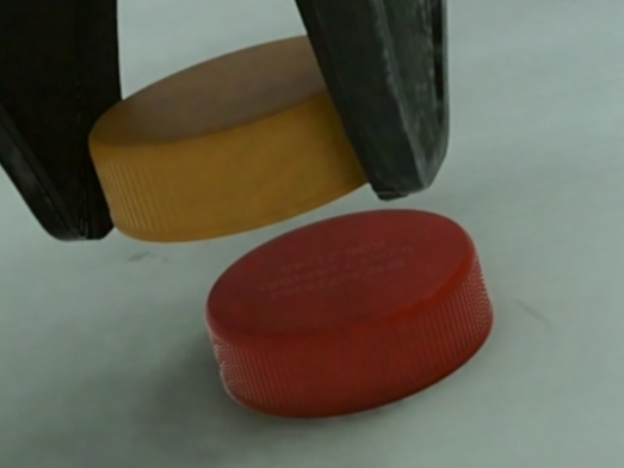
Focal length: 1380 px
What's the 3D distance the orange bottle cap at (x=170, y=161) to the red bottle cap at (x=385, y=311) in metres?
0.039
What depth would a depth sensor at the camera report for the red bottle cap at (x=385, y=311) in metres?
0.180
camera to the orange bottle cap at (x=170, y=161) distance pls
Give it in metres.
0.156
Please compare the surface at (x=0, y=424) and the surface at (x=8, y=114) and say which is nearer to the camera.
surface at (x=8, y=114)
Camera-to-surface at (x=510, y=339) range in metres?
0.189
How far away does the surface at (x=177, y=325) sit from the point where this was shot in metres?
0.220
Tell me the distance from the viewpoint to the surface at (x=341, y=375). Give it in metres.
0.180
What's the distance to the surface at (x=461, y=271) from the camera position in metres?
0.186
